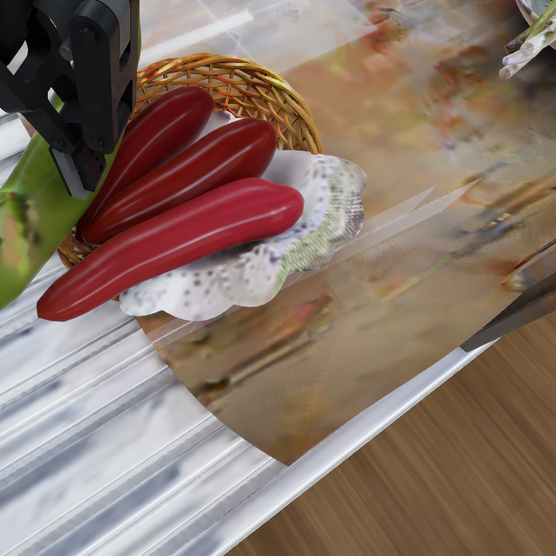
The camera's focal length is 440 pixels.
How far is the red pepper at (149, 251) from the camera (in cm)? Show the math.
Physical size ≈ 15.3 cm
Edge pixels: (42, 295), (298, 190)
Size in pixels = √((298 − 42)² + (295 − 190)²) = 277 px
Depth = focal length × physical size / size in pixels = 440 × 15.3 / 277 = 24.3 cm
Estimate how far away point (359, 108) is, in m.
0.365
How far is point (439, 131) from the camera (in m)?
0.359
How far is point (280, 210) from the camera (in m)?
0.251
